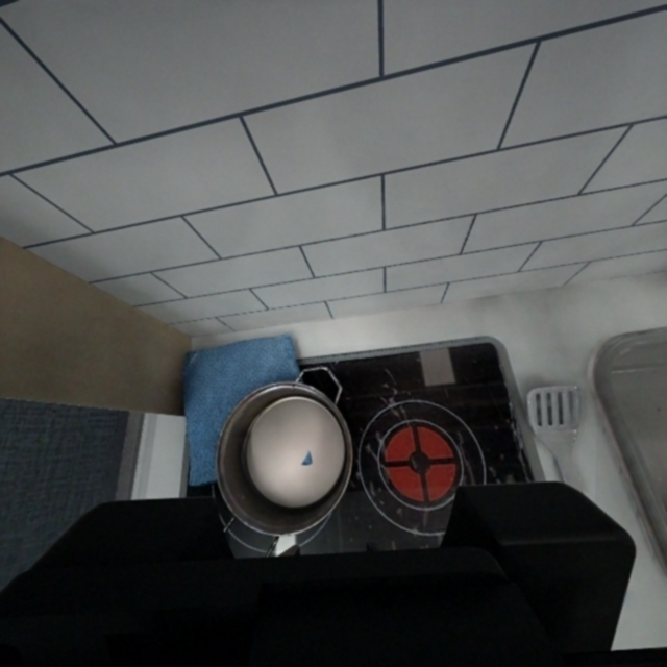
Q: So how far away from us is the spatula located at 566,436 in this picture? Report lengths in m. Format: JSON
A: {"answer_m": 0.206}
Q: Does the point at 424,331 sit beyond the 0.1 m mark from the camera? Format: JSON
A: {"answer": true}
Q: Tell me the distance between the camera and the silver pot located at 243,469. Report lengths in m. Format: JSON
A: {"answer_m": 0.229}
Q: Determine whether the point at 451,248 is located at a distance greater than 0.11 m from the camera. Format: JSON
A: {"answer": true}
Q: How far is the spatula located at 566,436 located from the silver pot located at 243,469? Report lengths in m. Format: JSON
A: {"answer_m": 0.242}
Q: what depth is the point at 549,450 at
Report lengths in m. Format: JSON
A: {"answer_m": 0.206}
Q: What is the depth value of the point at 282,260? Report lengths in m. Format: JSON
A: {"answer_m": 0.183}
Q: What's the depth to the point at 403,34? Report lengths in m. Format: JSON
A: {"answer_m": 0.085}
